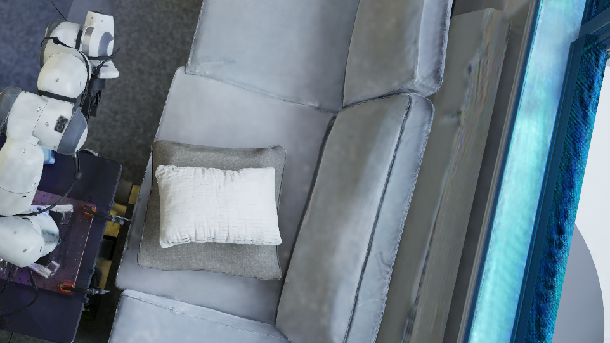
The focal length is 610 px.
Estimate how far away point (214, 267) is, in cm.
217.5
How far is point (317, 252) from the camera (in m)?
2.109
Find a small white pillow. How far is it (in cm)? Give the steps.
Pixel: (184, 217)
Edges: (160, 206), (275, 203)
Apparent size = √((275 - 160)² + (206 - 203)²) = 115 px
Physical size ≈ 38.9 cm
Distance from the camera = focal length × physical size / apparent size = 610 × 38.9 / 115 = 206.3 cm
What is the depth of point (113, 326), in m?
2.164
